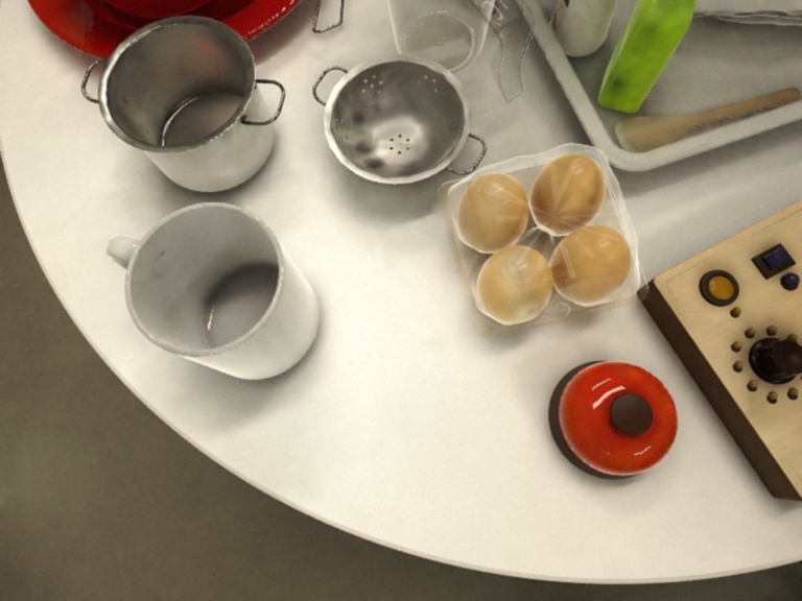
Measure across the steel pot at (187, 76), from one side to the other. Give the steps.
Real size: about 9.2 cm
Edges: (138, 148), (252, 53)
Size in the image = sqrt((252 - 138)^2 + (148 - 53)^2) = 148 px
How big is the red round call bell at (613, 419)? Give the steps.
Real size: about 7.1 cm
Edges: (548, 419), (677, 419)
Size in the image = 677 - 548 = 129 px
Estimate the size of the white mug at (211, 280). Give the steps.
Real size: about 10.8 cm
Edges: (182, 207), (252, 379)
Size in the image = sqrt((252 - 182)^2 + (379 - 207)^2) = 186 px
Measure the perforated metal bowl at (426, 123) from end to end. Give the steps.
Real size: about 9.8 cm
Edges: (325, 135), (470, 105)
Size in the image = sqrt((470 - 325)^2 + (135 - 105)^2) = 148 px
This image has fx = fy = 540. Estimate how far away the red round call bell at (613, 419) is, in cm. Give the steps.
Depth = focal length * real size / size in the image = 540 * 7.1 / 129 = 29.7 cm
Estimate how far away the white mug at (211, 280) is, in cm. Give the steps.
Depth = focal length * real size / size in the image = 540 * 10.8 / 186 = 31.4 cm
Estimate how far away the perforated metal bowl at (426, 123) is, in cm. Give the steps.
Depth = focal length * real size / size in the image = 540 * 9.8 / 148 = 35.8 cm
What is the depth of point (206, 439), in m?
0.347
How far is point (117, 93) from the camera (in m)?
0.352
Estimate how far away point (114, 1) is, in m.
0.394
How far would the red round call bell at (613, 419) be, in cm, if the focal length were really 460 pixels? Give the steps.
Depth = focal length * real size / size in the image = 460 * 7.1 / 129 = 25.3 cm
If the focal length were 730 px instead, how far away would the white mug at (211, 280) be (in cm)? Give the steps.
Depth = focal length * real size / size in the image = 730 * 10.8 / 186 = 42.4 cm
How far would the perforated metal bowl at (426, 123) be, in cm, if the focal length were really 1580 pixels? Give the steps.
Depth = focal length * real size / size in the image = 1580 * 9.8 / 148 = 104.6 cm
